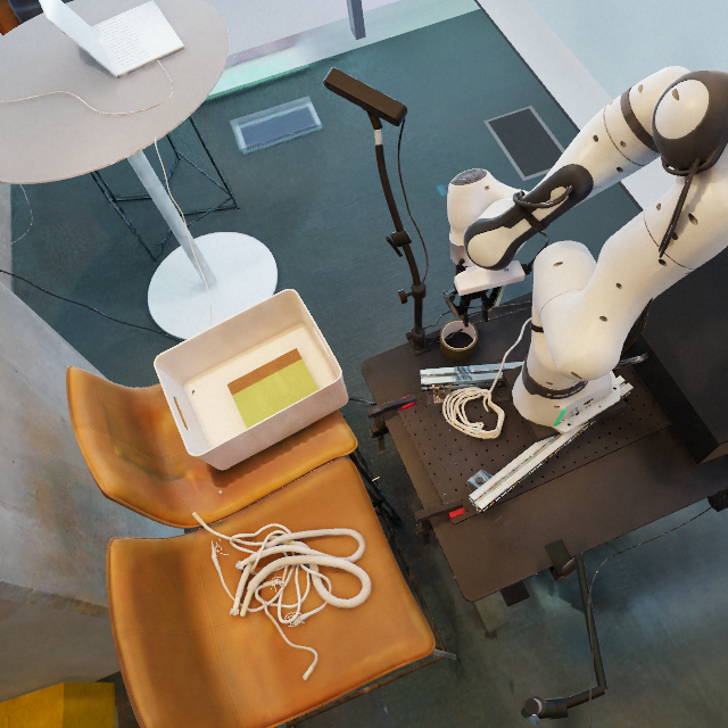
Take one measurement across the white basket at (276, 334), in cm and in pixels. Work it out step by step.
Real span ≈ 39.8 cm
Opposite edges: (175, 421), (325, 341)
Apparent span = √((325 - 175)² + (421 - 341)²) = 170 px
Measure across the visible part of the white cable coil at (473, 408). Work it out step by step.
Real span ≈ 11.0 cm
Opposite edges: (467, 434), (479, 388)
Apparent span = √((479 - 467)² + (434 - 388)²) = 48 px
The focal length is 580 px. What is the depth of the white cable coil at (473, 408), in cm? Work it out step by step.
Distance from the camera = focal length × real span / apparent span = 580 × 11.0 / 48 = 132.9 cm
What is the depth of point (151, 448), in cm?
141.5
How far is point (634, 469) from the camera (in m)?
1.23
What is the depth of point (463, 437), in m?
1.30
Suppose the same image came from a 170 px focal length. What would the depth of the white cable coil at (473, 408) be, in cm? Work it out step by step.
Distance from the camera = focal length × real span / apparent span = 170 × 11.0 / 48 = 39.0 cm
